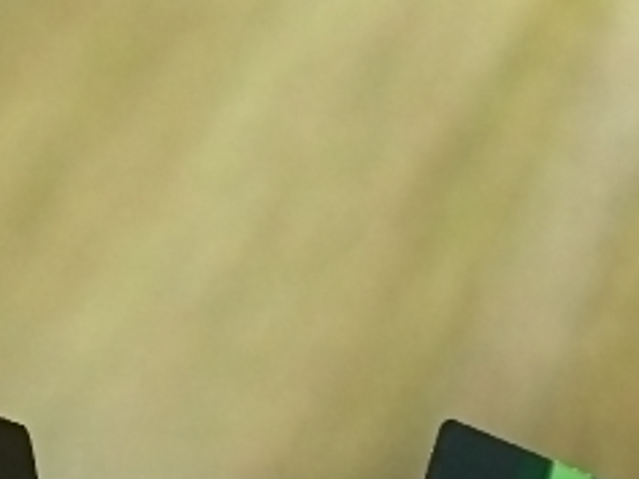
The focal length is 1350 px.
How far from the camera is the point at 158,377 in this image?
0.521 feet

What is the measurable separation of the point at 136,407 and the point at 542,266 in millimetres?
56

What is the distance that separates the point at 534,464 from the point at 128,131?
0.229 ft

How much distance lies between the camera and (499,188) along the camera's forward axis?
0.599 ft

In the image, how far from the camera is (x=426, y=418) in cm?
16.5

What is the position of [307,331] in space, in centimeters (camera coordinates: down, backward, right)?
(1.1, -16.6, -0.1)

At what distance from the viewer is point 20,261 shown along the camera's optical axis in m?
0.161

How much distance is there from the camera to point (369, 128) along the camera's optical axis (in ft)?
0.595

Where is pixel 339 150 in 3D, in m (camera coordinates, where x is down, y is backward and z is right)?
(-0.012, -0.179, 0.003)

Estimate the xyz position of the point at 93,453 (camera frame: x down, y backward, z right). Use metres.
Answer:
(0.023, -0.153, -0.024)

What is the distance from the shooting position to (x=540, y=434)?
0.168 m

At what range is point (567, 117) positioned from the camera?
0.191 metres

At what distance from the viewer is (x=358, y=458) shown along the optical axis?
16.0cm

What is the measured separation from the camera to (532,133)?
0.617 ft
